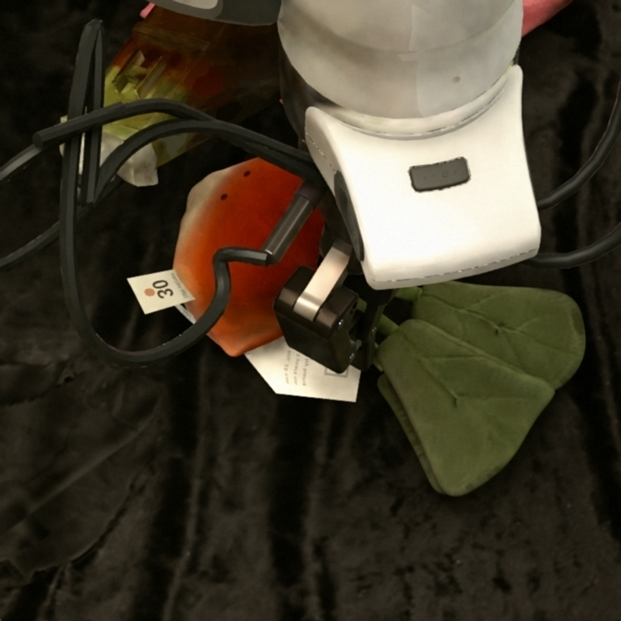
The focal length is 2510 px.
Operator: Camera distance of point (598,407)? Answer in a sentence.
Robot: From where the picture was taken, point (598,407) is about 111.2 centimetres away.
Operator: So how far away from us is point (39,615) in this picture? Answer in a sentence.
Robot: Point (39,615) sits 106.3 centimetres from the camera.
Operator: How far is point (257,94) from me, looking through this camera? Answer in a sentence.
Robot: The z-distance from the camera to point (257,94) is 94.4 centimetres.
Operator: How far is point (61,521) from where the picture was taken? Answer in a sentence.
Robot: Looking through the camera, point (61,521) is about 109.2 centimetres away.
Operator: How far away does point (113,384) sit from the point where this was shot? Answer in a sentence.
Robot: The estimated depth of point (113,384) from the camera is 111.9 centimetres.
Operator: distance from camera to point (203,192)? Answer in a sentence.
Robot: Point (203,192) sits 111.6 centimetres from the camera.
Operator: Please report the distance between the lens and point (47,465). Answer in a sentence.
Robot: The depth of point (47,465) is 110.5 centimetres.
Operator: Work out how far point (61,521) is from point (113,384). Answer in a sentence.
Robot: Between point (61,521) and point (113,384), the distance is 6.8 centimetres.
